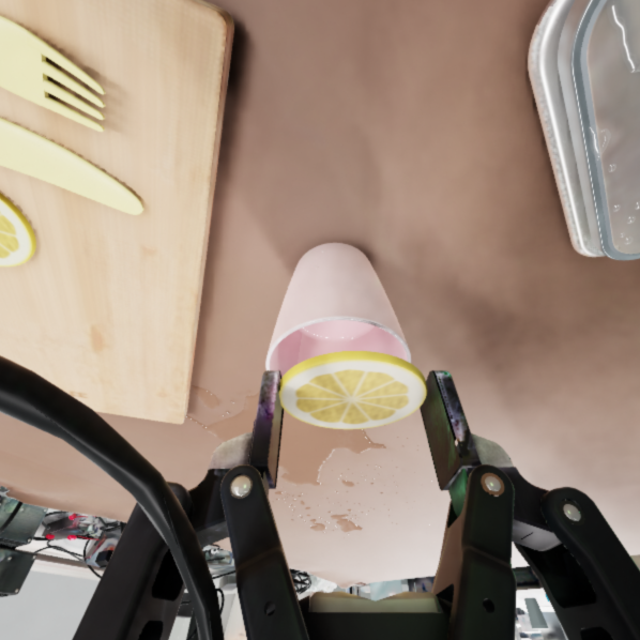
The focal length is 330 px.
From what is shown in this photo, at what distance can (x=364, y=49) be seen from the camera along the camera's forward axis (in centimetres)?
15.0

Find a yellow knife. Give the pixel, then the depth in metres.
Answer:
(30, 158), 0.162 metres

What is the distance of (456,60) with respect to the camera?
152 mm

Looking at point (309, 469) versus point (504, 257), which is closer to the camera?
point (504, 257)

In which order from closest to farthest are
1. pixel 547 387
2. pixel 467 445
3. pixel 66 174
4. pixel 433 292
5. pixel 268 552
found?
pixel 268 552
pixel 467 445
pixel 66 174
pixel 433 292
pixel 547 387

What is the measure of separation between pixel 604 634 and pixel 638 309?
264mm

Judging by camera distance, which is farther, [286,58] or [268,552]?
[286,58]

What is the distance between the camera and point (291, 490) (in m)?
0.523

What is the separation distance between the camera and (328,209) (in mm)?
201

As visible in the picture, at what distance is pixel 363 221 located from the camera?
206 millimetres

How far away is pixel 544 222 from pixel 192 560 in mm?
244

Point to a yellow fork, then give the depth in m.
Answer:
(10,65), 0.139 m

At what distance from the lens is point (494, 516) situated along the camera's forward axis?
8.6 centimetres

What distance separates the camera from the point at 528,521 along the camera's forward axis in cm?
9.0

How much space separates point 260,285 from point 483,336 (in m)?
0.190

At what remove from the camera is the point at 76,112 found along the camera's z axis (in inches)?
5.76

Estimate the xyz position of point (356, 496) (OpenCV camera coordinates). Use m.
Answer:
(0.062, 0.294, 0.542)

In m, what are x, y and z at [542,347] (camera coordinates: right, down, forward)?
(0.196, 0.024, 0.287)

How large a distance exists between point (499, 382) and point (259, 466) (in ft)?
0.977
